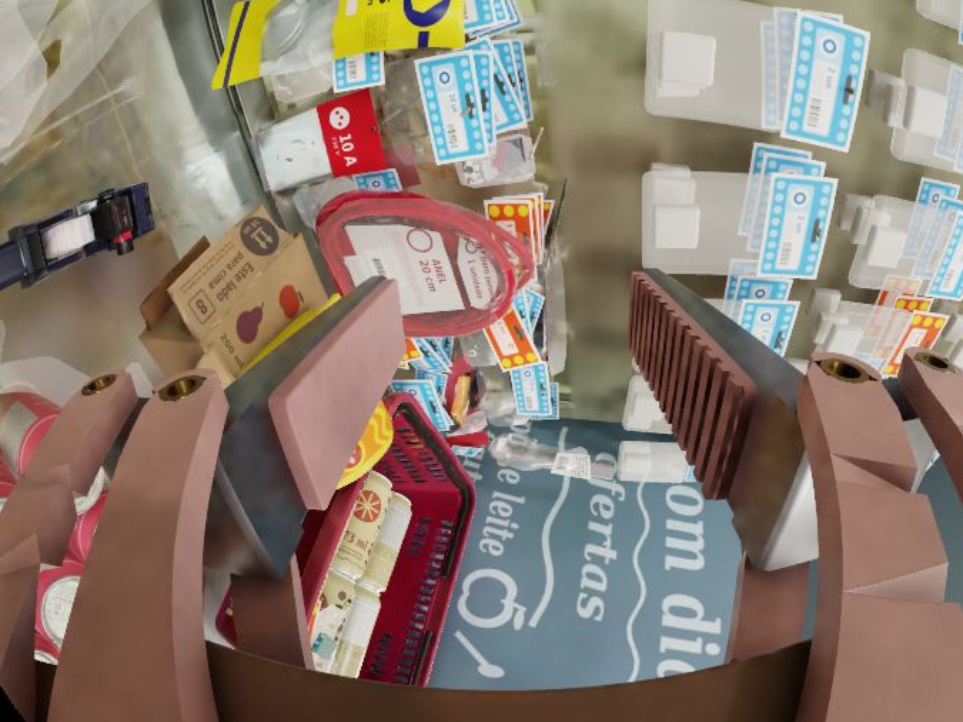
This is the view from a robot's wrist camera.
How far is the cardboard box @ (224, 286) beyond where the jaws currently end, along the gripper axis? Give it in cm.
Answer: 21.6
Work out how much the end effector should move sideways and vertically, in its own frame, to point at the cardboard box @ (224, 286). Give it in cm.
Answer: 26.2 left, then 4.6 down
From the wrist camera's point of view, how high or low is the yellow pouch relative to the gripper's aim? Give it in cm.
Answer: 18.8 up
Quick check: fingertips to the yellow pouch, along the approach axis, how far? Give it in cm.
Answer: 24.4
